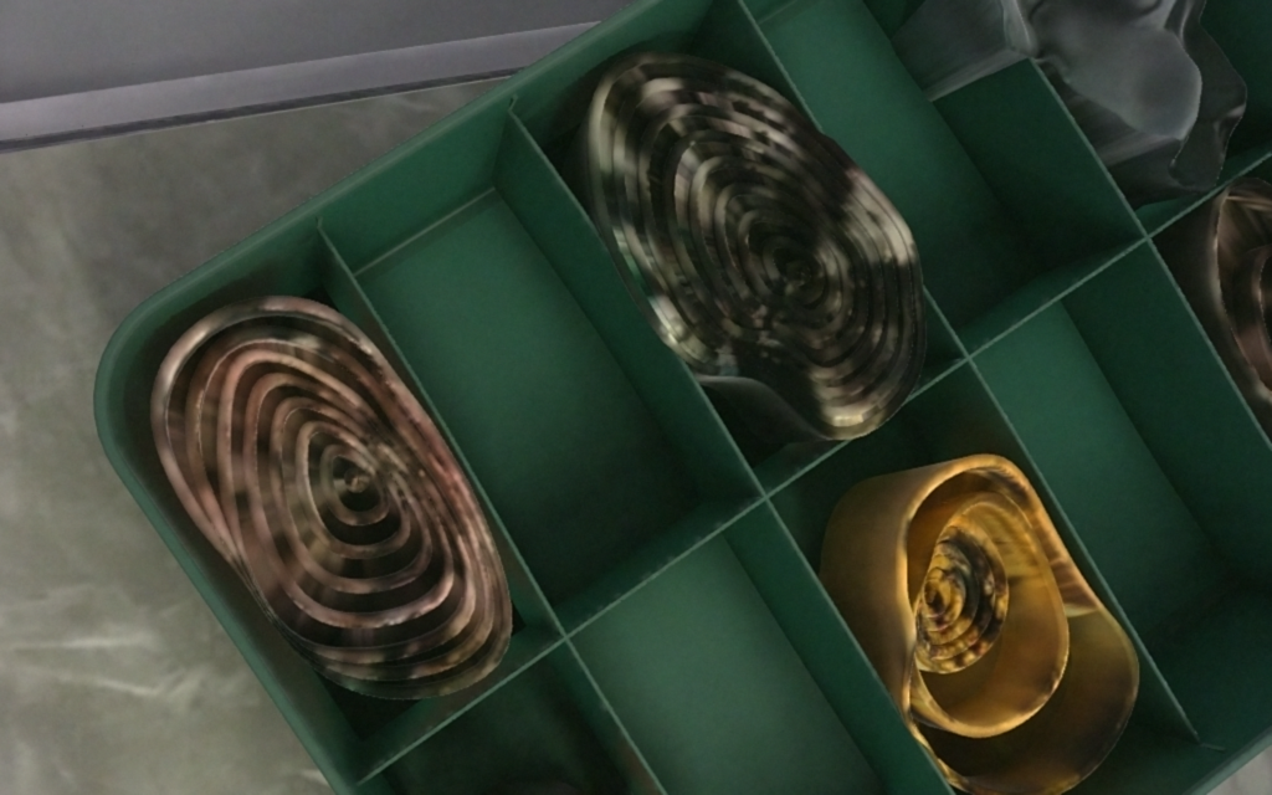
Side to side, the width of the brown striped fabric roll at pixel <357, 560> is about 5.6 centimeters.
Taking its longest dimension, the brown striped fabric roll at pixel <357, 560> measures about 10.5 centimeters.
The brown striped fabric roll at pixel <357, 560> lies at roughly 44.4 centimeters from the camera.
